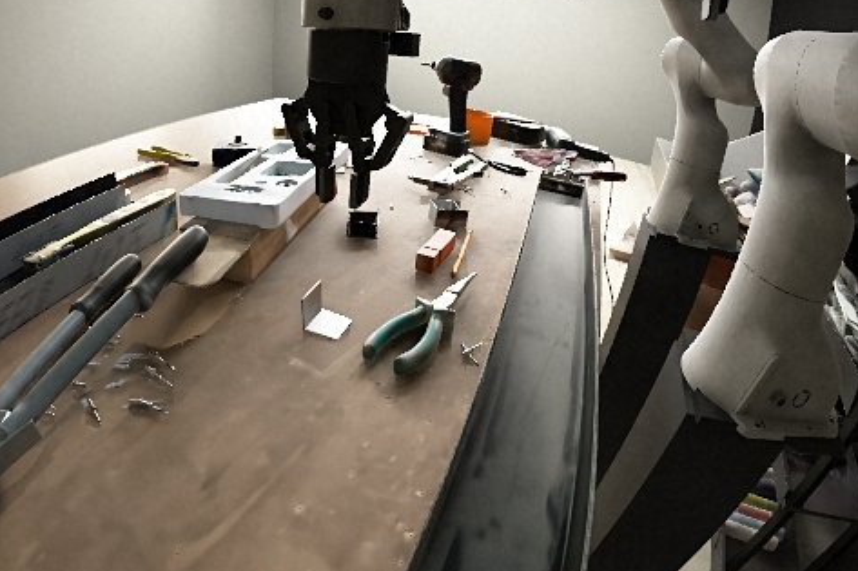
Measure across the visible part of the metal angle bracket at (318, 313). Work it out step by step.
True size ≈ 5.5 cm
Edges: (304, 296), (338, 338)
Size in the image = √((338 - 304)² + (338 - 296)²) = 54 px
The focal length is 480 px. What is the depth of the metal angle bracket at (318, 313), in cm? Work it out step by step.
Distance from the camera = focal length × true size / size in the image = 480 × 5.5 / 54 = 48.9 cm
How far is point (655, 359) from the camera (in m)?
0.912
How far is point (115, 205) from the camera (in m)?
0.609
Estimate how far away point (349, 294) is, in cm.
56.4
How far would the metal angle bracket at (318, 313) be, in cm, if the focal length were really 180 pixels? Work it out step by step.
Distance from the camera = focal length × true size / size in the image = 180 × 5.5 / 54 = 18.3 cm
